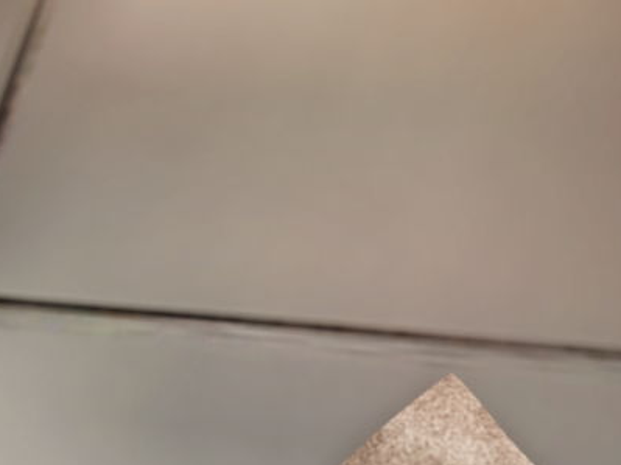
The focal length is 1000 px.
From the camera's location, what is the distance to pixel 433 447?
0.289 metres

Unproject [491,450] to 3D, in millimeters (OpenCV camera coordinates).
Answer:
(52, 63, 286)

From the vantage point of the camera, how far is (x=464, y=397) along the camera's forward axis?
297mm

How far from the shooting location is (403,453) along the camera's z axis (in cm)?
29.0

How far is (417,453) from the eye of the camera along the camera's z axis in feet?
0.947

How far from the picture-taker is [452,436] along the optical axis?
289 mm

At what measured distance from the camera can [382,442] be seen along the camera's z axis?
29.2 cm

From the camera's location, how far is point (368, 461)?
0.953 ft

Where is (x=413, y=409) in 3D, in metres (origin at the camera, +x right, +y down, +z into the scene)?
(0.031, 0.053, 0.296)

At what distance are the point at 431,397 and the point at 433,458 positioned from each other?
0.75 inches

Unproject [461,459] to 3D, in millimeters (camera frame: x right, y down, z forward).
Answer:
(44, 66, 286)

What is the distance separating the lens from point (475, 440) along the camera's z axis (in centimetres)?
28.8

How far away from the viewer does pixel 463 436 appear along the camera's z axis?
289mm
